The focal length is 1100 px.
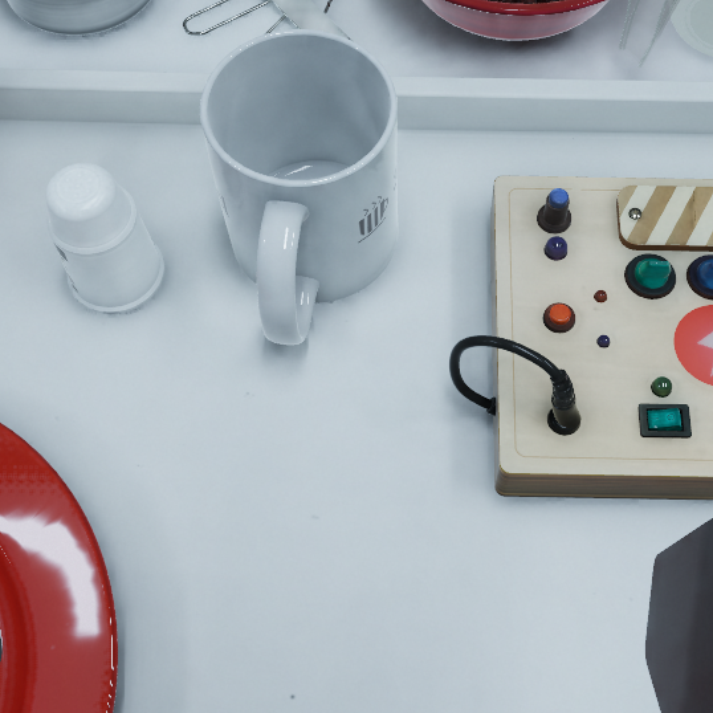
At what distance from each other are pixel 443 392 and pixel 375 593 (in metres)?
0.096

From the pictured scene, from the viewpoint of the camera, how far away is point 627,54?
0.590m

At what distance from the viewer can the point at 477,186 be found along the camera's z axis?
0.549 meters

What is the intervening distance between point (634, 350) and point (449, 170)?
143 mm

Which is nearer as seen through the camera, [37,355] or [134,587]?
[134,587]

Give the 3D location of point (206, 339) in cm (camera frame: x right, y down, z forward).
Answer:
(-7.0, -0.8, 51.6)

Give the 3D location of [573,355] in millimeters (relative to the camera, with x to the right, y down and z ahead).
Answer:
(93, 0, 471)

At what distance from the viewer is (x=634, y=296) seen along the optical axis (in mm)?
483

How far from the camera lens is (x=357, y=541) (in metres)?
0.470

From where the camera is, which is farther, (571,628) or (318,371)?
(318,371)

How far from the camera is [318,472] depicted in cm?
48.4

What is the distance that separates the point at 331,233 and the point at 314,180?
4.1cm

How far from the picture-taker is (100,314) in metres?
0.524

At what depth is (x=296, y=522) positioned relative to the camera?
1.557 ft

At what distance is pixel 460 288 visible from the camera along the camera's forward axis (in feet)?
1.715

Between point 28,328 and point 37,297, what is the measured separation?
0.054 ft

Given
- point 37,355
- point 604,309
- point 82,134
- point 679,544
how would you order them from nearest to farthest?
point 679,544, point 604,309, point 37,355, point 82,134

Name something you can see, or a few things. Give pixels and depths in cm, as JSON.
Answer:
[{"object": "mug", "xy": [317, 102], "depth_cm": 51.0}, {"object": "white shaker", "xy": [114, 255], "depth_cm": 48.7}]
